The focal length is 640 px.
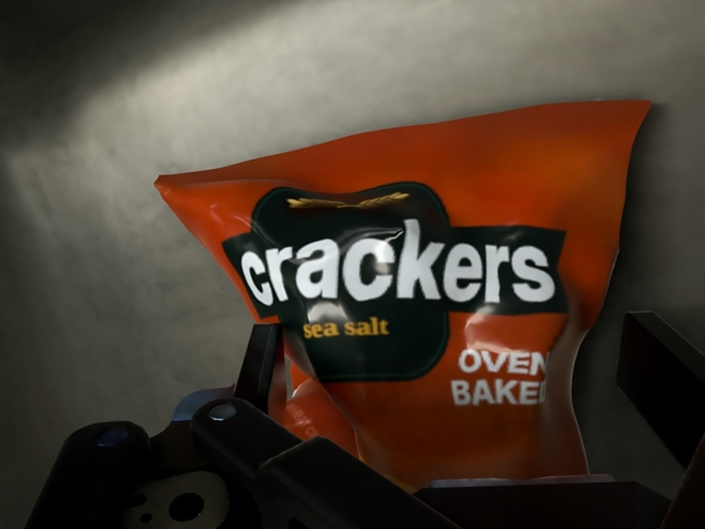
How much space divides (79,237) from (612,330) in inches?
7.72

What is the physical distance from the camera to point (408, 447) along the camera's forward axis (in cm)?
14.4

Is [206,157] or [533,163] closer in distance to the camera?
[533,163]

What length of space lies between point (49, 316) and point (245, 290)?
12.5 cm

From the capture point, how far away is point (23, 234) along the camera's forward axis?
24.6cm

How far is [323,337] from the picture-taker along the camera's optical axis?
0.475 feet

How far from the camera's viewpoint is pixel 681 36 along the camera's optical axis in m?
0.158

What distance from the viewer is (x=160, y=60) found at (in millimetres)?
220

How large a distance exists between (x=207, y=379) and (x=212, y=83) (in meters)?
0.111

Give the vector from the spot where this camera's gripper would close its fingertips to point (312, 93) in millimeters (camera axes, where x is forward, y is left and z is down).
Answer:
(27, 37, -72)

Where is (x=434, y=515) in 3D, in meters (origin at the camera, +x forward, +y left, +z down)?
(0.083, -0.011, 0.033)

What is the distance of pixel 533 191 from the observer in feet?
0.507

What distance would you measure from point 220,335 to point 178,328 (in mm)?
19

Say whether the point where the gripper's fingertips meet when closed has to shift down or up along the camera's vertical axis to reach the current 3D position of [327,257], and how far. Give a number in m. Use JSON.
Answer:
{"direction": "up", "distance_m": 0.020}

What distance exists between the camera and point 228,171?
18.2cm

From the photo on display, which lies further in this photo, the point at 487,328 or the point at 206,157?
the point at 206,157

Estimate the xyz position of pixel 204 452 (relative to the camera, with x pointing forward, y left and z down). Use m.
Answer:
(0.110, 0.026, 0.032)

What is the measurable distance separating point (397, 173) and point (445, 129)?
2.0 cm

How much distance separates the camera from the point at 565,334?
0.153 metres

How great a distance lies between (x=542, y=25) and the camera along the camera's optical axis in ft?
0.557

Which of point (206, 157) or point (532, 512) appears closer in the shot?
point (532, 512)

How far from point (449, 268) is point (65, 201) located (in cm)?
16.9

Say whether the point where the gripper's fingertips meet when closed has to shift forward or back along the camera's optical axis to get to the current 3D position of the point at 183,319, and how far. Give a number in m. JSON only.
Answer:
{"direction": "forward", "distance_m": 0.072}

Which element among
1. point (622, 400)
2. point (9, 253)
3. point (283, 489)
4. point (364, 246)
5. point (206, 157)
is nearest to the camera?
point (283, 489)

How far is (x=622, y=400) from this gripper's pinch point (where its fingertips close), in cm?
6.0

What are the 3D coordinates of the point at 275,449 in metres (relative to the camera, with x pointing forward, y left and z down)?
(0.103, 0.013, 0.030)

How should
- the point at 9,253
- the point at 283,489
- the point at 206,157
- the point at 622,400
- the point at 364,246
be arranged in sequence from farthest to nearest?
the point at 9,253, the point at 206,157, the point at 622,400, the point at 364,246, the point at 283,489
